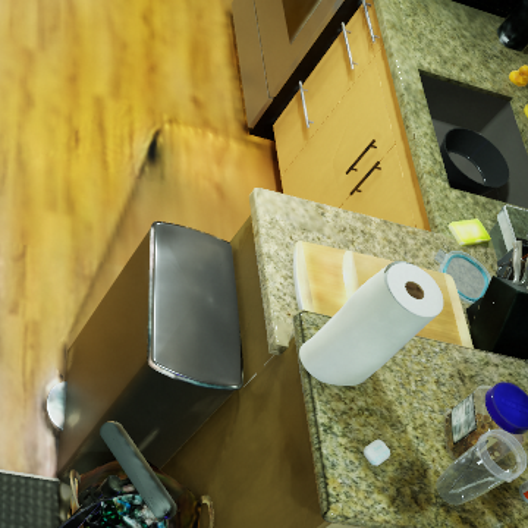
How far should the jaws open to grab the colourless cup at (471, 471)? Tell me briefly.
To fit around the colourless cup at (471, 471), the fingers should spread 0.09 meters.

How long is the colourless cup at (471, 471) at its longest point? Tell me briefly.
The longest measurement of the colourless cup at (471, 471) is around 0.20 meters.

